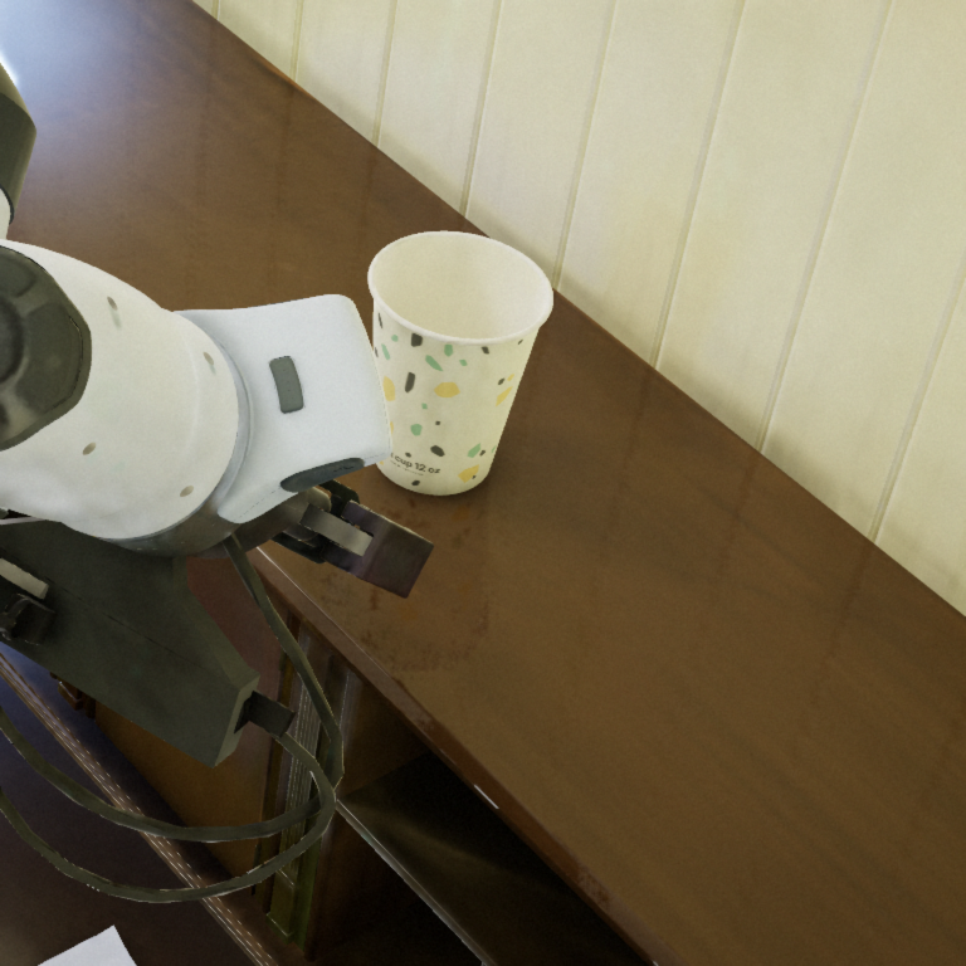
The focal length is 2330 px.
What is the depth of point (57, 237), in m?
1.269
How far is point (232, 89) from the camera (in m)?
1.406
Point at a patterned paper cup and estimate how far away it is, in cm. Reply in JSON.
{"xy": [463, 374], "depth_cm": 109.2}
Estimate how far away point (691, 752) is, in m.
1.049
